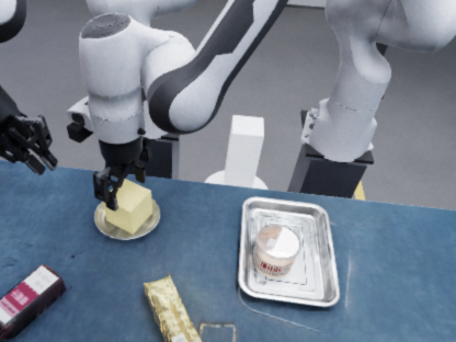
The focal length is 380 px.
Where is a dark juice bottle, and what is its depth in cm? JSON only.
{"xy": [36, 301], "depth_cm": 63.1}
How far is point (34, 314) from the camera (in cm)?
63.8
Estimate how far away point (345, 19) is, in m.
0.78
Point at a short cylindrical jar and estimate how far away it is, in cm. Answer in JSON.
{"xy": [264, 263], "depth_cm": 70.5}
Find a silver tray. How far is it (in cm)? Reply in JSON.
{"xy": [310, 268], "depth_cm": 74.9}
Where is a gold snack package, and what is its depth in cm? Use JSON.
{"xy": [161, 289], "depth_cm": 65.7}
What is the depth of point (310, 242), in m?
0.79
